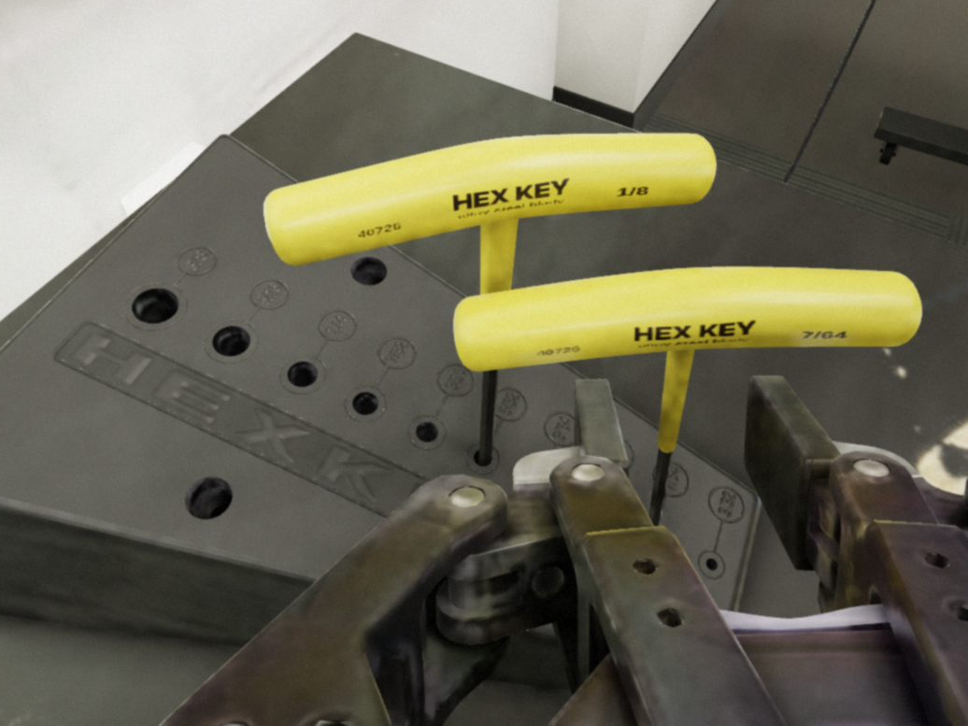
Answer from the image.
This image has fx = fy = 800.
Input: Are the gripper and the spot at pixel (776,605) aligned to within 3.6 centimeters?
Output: no
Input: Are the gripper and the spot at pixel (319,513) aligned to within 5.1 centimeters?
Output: no
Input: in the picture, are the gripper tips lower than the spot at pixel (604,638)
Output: no
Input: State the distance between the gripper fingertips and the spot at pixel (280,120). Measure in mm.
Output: 233 millimeters
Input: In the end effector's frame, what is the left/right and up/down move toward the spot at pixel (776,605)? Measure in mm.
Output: right 34 millimeters and down 65 millimeters
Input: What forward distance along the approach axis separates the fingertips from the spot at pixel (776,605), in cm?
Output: 2.4 centimeters
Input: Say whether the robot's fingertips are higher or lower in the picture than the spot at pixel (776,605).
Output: higher
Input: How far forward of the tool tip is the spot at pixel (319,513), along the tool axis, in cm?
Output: 1.5 centimeters
